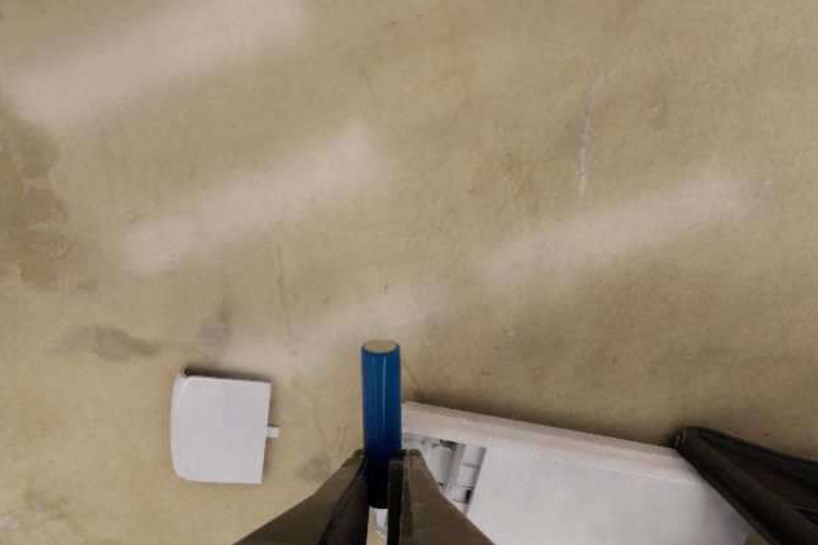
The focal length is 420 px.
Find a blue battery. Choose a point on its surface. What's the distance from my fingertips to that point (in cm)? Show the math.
Where the fingertips would meet: at (382, 455), depth ≈ 11.1 cm
Blue battery: at (379, 425), depth ≈ 10.5 cm
Ahead = object depth - fingertip depth = 10.5 - 11.1 = -0.6 cm
Right of the fingertips ≈ 0.0 cm
Down from the fingertips ≈ -1.0 cm
Straight-line distance = sqrt(ahead^2 + right^2 + down^2) = sqrt((-0.6)^2 + 0.0^2 + (-1.0)^2) = 1.2 cm
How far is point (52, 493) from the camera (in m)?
0.177
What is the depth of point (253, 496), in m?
0.174
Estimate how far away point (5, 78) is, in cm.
12.8
